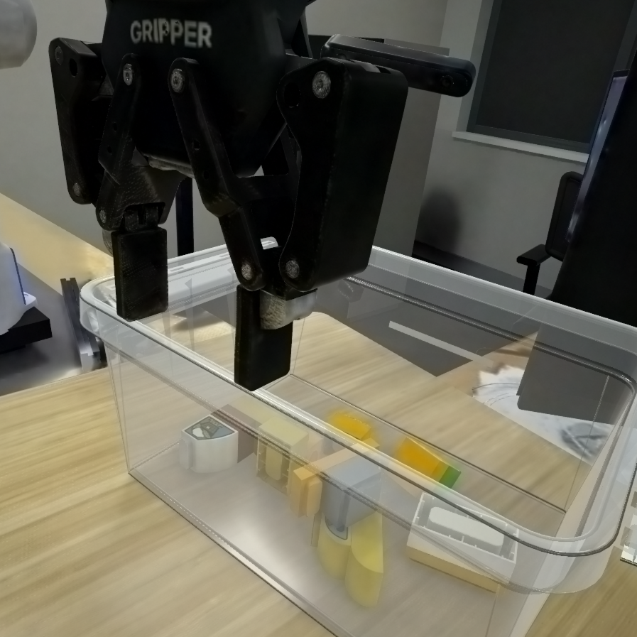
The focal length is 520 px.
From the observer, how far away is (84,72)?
18.8 centimetres

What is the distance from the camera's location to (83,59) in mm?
187

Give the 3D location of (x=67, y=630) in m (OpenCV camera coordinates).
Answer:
(-0.138, 0.172, 0.281)

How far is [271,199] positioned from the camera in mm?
164

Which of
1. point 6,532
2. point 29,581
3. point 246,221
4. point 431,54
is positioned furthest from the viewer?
point 431,54

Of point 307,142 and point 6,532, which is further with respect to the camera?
point 6,532

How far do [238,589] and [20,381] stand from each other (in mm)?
444

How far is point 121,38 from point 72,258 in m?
0.956

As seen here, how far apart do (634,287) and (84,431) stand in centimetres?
47.6

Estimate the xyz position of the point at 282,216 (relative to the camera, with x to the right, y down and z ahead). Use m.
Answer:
(-0.012, -0.034, 0.173)

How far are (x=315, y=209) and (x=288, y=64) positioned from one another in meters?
0.040

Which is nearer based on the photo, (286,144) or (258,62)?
(258,62)

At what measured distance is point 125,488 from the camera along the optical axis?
14.87 inches

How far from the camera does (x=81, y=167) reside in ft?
0.675

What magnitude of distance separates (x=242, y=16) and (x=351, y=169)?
50 millimetres

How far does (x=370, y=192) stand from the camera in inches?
5.75

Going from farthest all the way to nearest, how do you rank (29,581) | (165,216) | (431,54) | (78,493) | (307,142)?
1. (431,54)
2. (78,493)
3. (29,581)
4. (165,216)
5. (307,142)

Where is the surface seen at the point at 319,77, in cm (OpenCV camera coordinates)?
(0.0, -5.7, 12.5)

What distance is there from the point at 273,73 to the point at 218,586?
0.956 feet

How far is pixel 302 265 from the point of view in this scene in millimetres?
144

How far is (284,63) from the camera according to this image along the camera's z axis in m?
0.141

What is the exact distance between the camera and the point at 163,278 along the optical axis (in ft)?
0.740
